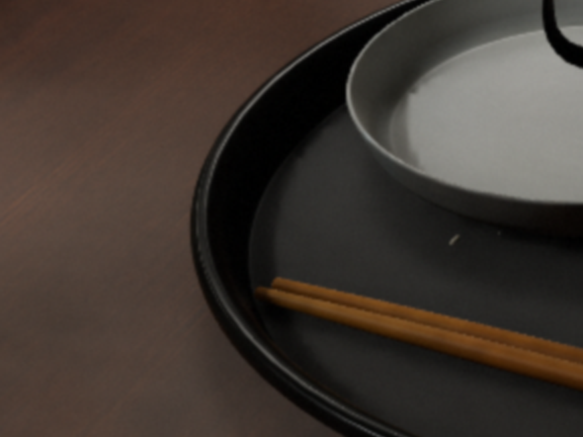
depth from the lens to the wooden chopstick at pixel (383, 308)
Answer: About 60.1 centimetres.
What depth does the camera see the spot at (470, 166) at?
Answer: About 67.7 centimetres.
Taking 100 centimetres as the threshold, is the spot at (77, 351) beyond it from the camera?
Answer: No.
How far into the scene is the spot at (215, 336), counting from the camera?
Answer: About 61.8 centimetres.
